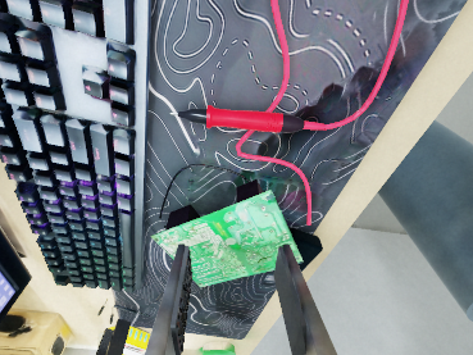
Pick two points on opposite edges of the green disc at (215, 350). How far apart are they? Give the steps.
True size ≈ 8.1 cm
Edges: (202, 350), (234, 350)
Size in pixels = 234 - 202 = 32 px
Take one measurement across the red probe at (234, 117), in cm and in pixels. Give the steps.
True size ≈ 14.0 cm
Edges: (169, 113), (324, 124)
Size in pixels = √((324 - 169)² + (124 - 113)²) = 155 px
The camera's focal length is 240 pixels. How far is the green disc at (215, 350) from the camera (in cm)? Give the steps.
Depth = focal length · true size / size in pixels = 240 · 8.1 / 32 = 60.8 cm
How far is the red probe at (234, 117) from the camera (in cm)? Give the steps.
Depth = focal length · true size / size in pixels = 240 · 14.0 / 155 = 21.7 cm
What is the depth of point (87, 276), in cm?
36.9
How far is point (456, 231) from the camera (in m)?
0.357
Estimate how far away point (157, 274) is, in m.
0.414
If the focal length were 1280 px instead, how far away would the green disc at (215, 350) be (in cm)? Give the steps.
Depth = focal length · true size / size in pixels = 1280 · 8.1 / 32 = 324.0 cm
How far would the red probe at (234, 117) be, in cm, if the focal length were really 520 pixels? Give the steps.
Depth = focal length · true size / size in pixels = 520 · 14.0 / 155 = 47.0 cm
